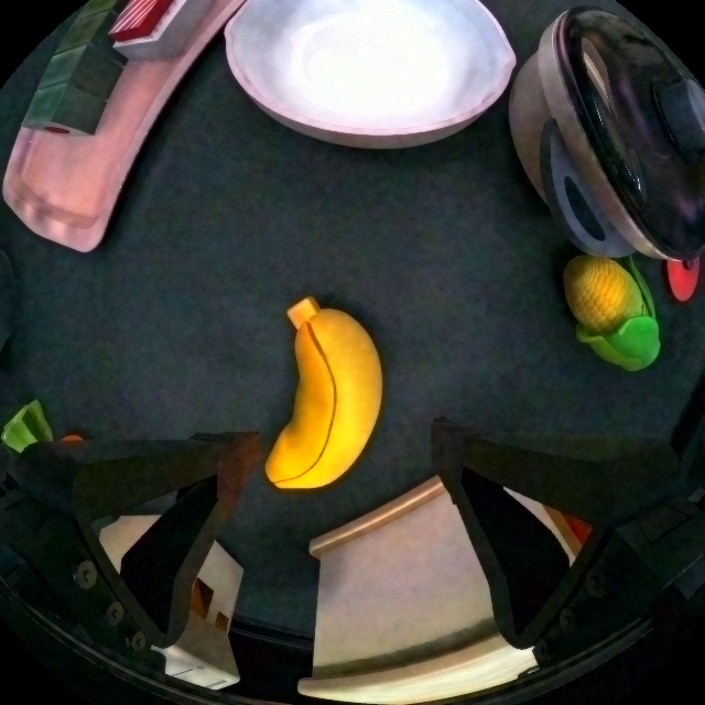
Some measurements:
fingertip-to-toy tray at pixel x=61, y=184 lateral offset:
6.9 inches to the left
the spot at pixel x=386, y=63 left-right relation to gripper:
Right
the toy tray along-axis offset from fingertips:
1.1 inches
